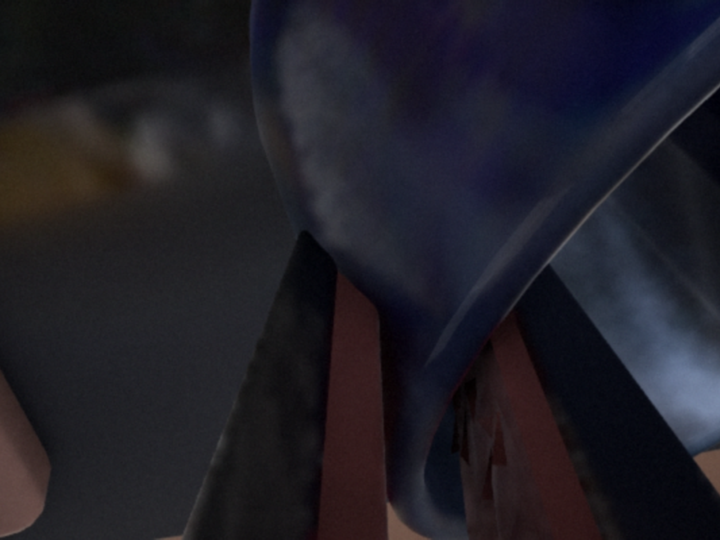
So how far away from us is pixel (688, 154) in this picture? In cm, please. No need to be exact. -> around 12 centimetres
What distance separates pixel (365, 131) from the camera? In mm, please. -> around 60 millimetres
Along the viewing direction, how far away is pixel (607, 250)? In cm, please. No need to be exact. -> around 12 centimetres
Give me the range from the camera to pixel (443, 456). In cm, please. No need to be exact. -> around 9 centimetres
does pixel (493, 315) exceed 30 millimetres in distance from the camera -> yes
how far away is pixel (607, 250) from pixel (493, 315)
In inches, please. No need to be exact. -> around 3 inches
